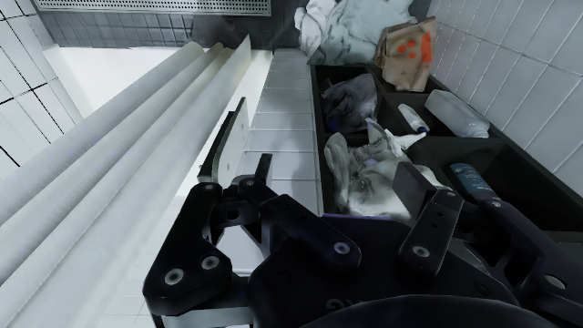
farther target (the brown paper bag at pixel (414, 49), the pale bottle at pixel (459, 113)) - The brown paper bag
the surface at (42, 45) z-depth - 96.5 cm
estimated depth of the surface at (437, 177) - 42.4 cm
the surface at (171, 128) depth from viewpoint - 41.0 cm
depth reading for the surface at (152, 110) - 51.4 cm
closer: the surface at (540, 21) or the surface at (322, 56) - The surface at (540, 21)
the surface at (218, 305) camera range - 6.9 cm
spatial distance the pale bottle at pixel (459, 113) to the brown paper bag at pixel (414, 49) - 27.8 cm
